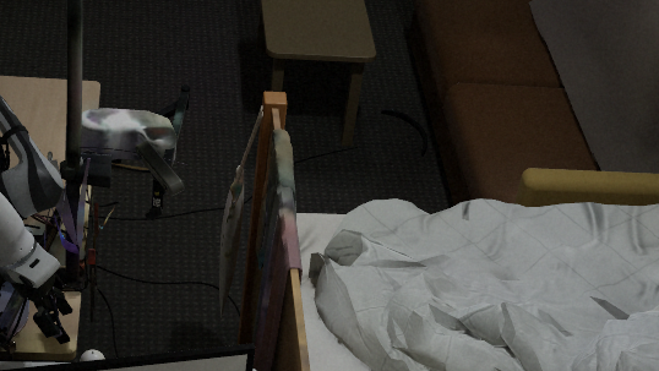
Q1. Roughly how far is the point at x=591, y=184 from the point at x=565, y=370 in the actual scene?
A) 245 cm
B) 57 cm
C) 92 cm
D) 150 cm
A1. C

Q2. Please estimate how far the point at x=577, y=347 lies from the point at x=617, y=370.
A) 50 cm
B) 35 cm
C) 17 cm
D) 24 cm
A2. D

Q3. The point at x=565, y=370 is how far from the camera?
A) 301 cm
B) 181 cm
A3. A

